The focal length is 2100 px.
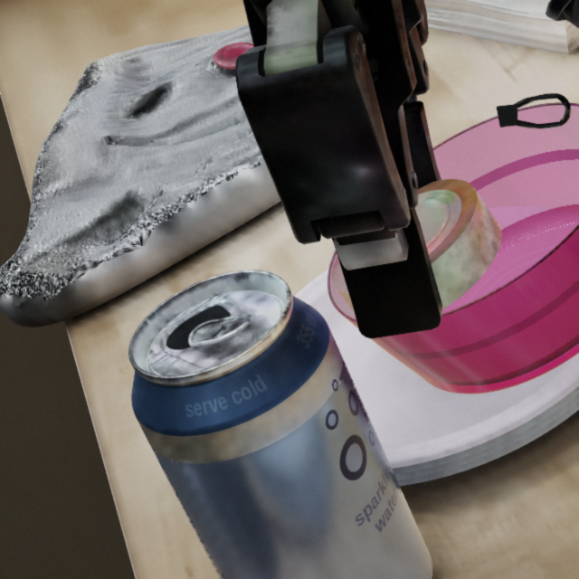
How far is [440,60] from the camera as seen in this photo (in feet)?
3.33

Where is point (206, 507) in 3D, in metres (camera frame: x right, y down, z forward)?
(-0.025, 0.067, 0.646)

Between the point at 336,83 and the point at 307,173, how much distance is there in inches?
1.14

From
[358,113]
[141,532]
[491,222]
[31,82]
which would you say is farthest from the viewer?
[31,82]

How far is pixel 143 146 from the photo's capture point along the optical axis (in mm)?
988

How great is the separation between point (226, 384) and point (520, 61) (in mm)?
405

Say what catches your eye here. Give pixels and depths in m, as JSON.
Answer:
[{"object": "soda can", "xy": [295, 413], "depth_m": 0.627}]

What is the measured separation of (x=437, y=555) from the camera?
0.71 m

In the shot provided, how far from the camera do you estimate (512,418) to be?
2.342ft

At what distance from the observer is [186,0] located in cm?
119.7

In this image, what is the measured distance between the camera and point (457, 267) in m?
0.54

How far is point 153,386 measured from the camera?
0.63 m

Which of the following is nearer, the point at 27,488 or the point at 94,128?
the point at 94,128

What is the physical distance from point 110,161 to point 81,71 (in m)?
0.20

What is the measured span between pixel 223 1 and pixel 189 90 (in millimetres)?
186

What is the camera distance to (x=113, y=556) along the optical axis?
1.53 m

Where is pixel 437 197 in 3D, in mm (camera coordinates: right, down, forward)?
(40, -25, 562)

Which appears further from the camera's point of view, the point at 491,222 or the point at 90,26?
the point at 90,26
